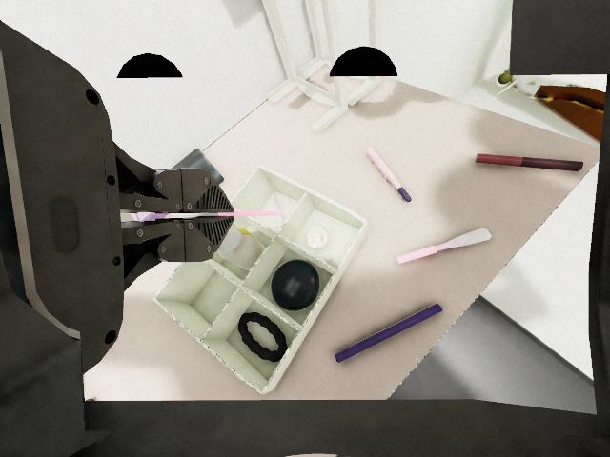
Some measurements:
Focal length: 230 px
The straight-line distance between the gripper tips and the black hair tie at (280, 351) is 0.169 m.
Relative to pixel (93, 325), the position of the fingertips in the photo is higher.
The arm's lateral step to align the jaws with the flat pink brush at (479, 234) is 0.276 m right.
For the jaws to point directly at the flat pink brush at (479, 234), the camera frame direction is down.
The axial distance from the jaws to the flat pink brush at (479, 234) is 0.077 m.
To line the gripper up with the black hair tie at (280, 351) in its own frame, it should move 0.047 m right and 0.156 m down.
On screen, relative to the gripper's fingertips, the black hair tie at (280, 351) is lower.
